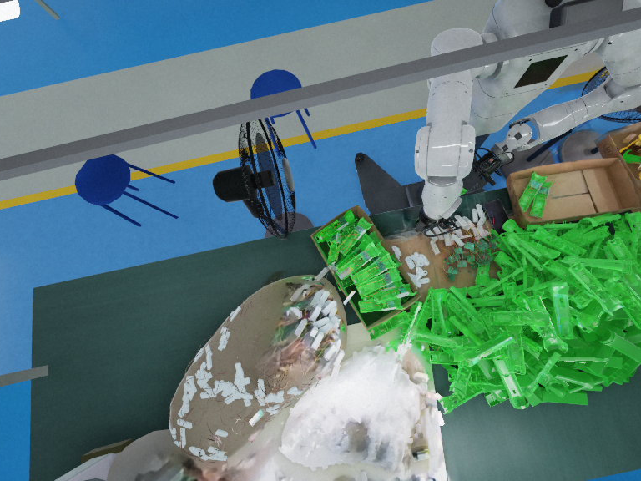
the cardboard box near (588, 199) depth (from camera): 104 cm
the surface at (406, 333) distance to camera: 102 cm
nearer of the surface at (427, 131) and the surface at (405, 229): the surface at (427, 131)
lens-to-standing fan near (235, 184) distance: 104 cm
the surface at (552, 165) depth (from camera): 103 cm
the surface at (640, 432) camera depth: 87 cm
